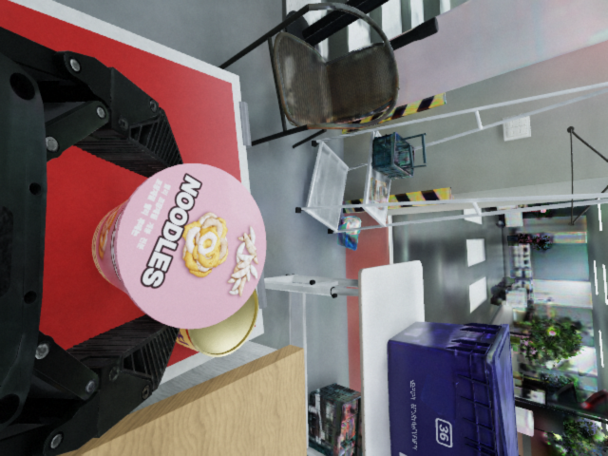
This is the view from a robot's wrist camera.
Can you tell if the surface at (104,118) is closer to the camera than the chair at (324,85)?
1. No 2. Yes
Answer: 2
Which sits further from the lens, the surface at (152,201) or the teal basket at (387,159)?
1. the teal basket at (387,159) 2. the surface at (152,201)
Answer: 1
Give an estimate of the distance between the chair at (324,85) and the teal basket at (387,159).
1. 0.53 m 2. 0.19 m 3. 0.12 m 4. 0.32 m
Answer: 1
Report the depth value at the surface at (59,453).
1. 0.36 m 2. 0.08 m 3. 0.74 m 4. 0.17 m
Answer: 2
